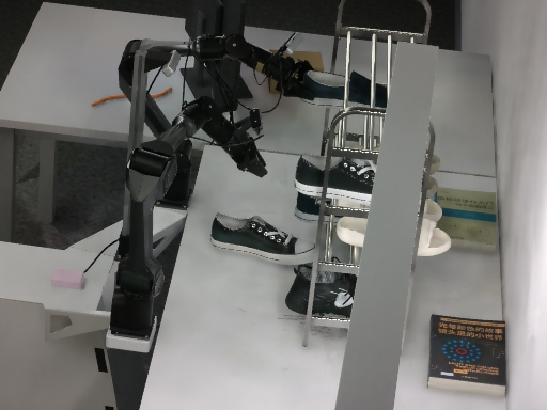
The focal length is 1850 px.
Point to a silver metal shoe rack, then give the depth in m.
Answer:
(322,320), 4.210 m

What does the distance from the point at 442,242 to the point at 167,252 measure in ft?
6.13

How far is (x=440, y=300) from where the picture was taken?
14.668ft

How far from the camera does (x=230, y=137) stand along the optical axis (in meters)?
4.27

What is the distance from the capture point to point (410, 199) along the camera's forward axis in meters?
3.06

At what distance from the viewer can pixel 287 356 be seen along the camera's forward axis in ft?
13.80

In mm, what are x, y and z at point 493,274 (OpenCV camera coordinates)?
(544, 174, 4596)

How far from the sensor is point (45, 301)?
4.46 metres

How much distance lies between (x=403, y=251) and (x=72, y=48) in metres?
2.76

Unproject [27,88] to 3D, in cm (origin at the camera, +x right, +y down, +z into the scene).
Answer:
(-69.8, -33.1, 525.0)

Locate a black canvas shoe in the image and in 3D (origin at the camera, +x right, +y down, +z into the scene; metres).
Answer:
(225, 236), at (-0.117, 0.077, 4.555)

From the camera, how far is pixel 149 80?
5362mm

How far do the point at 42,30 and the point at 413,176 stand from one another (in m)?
2.67

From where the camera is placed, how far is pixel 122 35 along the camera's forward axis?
5608mm

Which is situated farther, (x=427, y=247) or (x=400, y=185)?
(x=427, y=247)

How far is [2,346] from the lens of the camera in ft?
14.82

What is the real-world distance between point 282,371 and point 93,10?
6.424 feet

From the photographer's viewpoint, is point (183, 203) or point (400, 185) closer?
point (400, 185)

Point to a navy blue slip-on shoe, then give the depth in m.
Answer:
[325,97], 4.490 m

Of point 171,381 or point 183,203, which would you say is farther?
point 183,203
